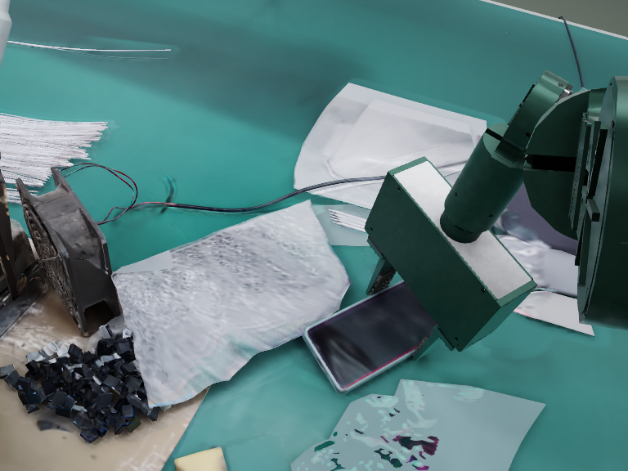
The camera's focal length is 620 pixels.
range to the spot at pixel <150, 359> (inches)	22.2
larger camera distance the spot at pixel <94, 140> or the dark fan at <80, 244>	spot at pixel <94, 140>
camera proximity the spot at pixel <452, 135> vs the bubble wrap at <247, 266>	bubble wrap at <247, 266>
